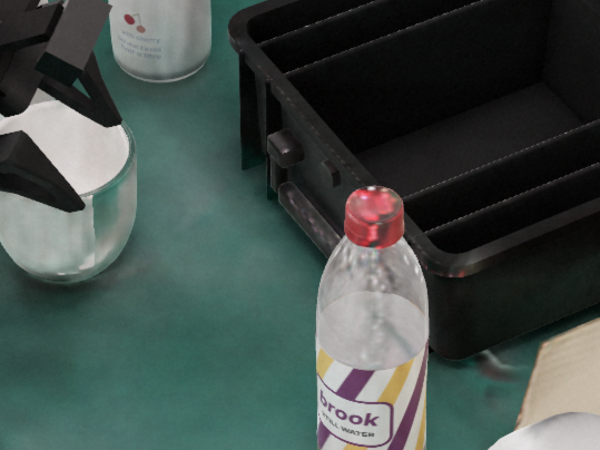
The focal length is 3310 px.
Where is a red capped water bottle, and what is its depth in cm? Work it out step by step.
Pixel: (377, 398)
Opposite edges: (317, 374), (426, 374)
Apparent size = 426 - 317 = 109 px
True size ≈ 6.1 cm
Distance = focal length × true size / apparent size = 3310 × 6.1 / 109 = 185.2 cm
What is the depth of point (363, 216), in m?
1.774
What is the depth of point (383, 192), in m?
1.787
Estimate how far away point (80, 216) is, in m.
2.015
